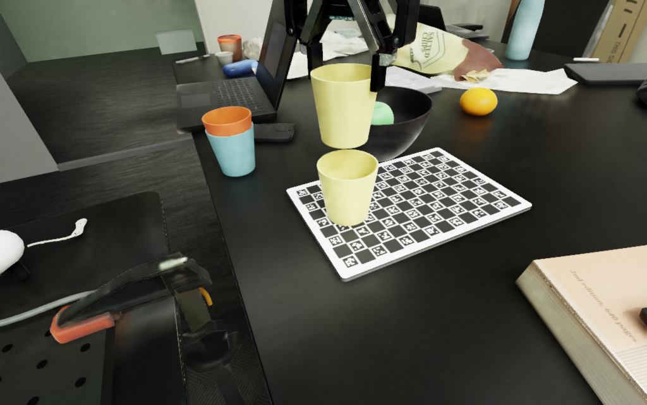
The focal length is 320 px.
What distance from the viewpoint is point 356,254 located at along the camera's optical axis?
39.1 centimetres

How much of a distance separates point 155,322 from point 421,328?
0.238 metres

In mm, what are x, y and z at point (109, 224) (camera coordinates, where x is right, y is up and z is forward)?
(-230, -23, 345)

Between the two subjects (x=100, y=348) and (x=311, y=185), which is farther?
(x=311, y=185)

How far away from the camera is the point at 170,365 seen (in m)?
0.219

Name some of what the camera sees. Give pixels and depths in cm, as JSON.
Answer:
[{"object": "checkerboard calibration board", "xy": [457, 202], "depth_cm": 46.3}, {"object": "yellow cup", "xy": [337, 118], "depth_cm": 35.3}]

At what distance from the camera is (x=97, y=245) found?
319mm

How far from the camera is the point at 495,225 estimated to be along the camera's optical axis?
0.431 metres

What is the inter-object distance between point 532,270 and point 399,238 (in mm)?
144

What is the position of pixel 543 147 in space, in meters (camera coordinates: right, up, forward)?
(0.407, 0.103, 0.596)

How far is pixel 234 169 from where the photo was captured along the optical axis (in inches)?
21.35

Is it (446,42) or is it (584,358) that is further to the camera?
(446,42)

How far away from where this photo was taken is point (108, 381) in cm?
20.9

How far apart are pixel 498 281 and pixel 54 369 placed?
400mm

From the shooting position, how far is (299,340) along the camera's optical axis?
31.2cm

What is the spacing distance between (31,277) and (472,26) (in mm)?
2008

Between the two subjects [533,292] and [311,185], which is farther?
[311,185]

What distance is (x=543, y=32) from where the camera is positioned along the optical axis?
1575 millimetres
